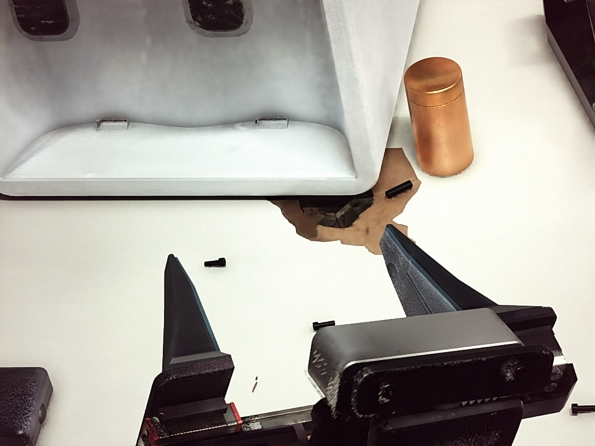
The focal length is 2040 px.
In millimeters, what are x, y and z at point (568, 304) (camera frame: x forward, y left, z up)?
(1093, -146, -44)

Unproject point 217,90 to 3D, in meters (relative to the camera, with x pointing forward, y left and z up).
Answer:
(1.211, 0.048, 0.079)

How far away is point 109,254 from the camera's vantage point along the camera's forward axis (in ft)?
3.90

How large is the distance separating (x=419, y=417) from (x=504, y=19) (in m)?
0.67

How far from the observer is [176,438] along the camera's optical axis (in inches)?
27.69

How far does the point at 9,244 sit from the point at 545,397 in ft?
1.72

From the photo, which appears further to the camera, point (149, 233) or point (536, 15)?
point (536, 15)

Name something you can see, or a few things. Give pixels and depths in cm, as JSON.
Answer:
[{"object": "copper coloured cylinder", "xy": [440, 148], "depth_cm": 117.2}]

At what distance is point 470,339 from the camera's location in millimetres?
660

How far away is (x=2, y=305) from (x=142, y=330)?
0.09 meters

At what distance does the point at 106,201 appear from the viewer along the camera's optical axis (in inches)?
48.16

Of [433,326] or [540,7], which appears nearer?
[433,326]

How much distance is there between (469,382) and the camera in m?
0.66

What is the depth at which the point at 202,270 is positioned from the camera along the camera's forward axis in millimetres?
1163

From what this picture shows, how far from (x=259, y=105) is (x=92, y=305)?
16.2 cm

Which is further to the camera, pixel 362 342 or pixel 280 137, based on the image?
pixel 280 137

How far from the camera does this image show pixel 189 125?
4.038ft

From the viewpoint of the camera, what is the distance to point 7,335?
1151 millimetres
